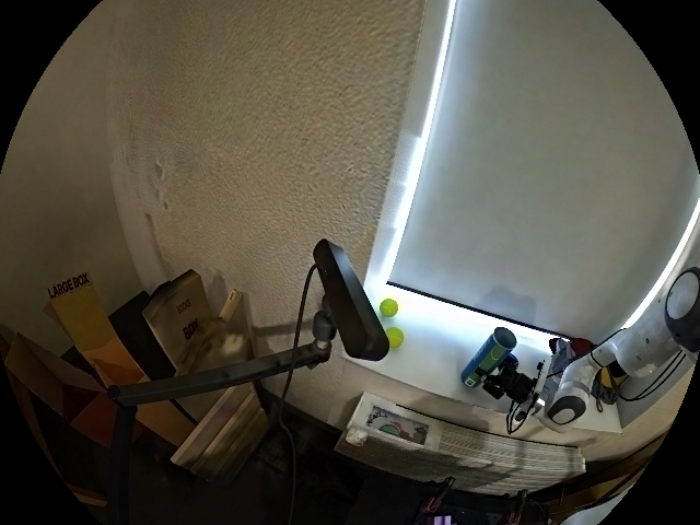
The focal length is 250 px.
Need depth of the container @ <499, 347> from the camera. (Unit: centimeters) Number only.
49.3
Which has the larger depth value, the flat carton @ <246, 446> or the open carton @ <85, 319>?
flat carton
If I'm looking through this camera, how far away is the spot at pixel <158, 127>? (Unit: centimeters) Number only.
58.1
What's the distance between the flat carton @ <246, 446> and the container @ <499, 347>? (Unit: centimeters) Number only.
109.5
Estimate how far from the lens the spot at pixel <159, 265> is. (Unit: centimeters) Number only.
105.0
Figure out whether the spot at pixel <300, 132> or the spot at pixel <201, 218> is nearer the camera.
spot at pixel <300, 132>
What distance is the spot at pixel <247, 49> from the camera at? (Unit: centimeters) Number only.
36.1
